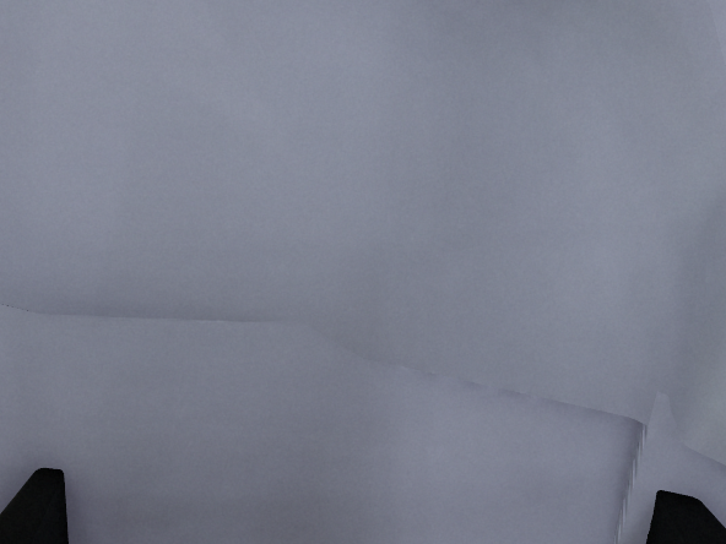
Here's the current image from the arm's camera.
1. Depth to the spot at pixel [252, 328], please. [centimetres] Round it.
10 centimetres.
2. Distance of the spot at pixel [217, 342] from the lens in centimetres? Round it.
10 centimetres.
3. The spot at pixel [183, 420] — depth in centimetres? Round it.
10 centimetres.
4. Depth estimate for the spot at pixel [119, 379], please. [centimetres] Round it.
10 centimetres.
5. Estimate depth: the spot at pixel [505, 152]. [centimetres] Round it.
9 centimetres.
